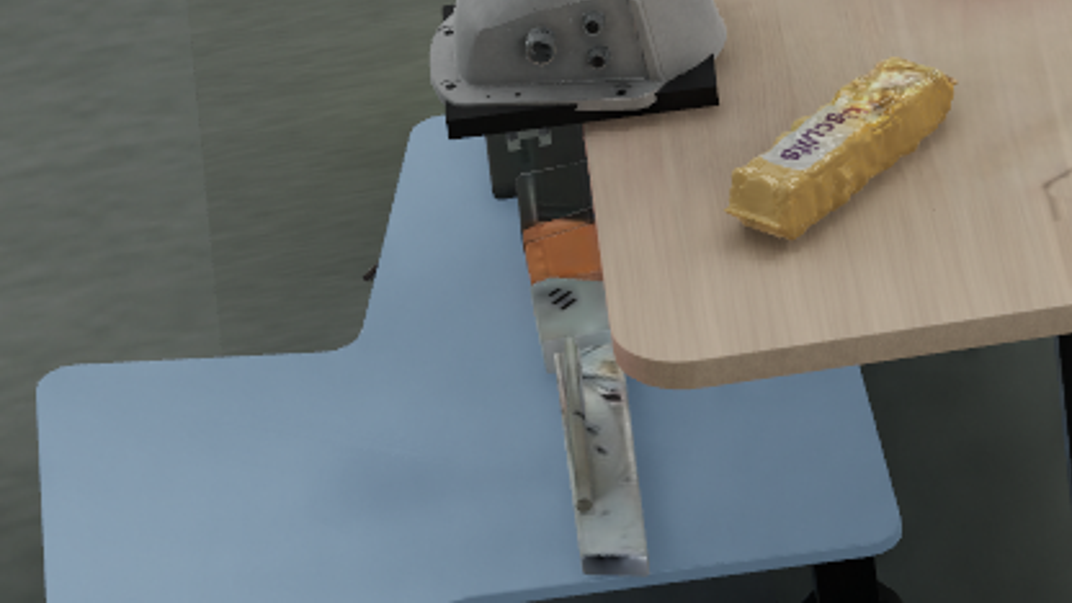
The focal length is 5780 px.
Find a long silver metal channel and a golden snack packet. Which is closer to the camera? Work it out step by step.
Long silver metal channel: pixel (612, 485), depth ≈ 476.2 cm
Golden snack packet: pixel (841, 127), depth ≈ 416.5 cm
Compare the depths: 416.5 < 476.2
Closer: golden snack packet
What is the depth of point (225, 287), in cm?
546.6
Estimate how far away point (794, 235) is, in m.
4.13
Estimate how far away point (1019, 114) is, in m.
4.25
